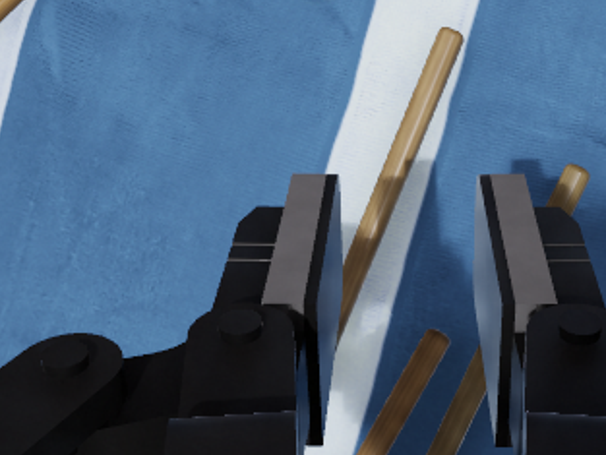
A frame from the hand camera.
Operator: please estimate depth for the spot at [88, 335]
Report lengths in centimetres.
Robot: 13.1
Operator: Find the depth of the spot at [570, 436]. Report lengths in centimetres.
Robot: 10.4
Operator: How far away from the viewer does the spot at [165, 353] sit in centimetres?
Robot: 13.5
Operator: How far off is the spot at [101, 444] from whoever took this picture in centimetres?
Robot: 12.5
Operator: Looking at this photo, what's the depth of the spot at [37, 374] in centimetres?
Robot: 12.5
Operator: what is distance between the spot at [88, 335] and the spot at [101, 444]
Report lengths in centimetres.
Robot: 1.3
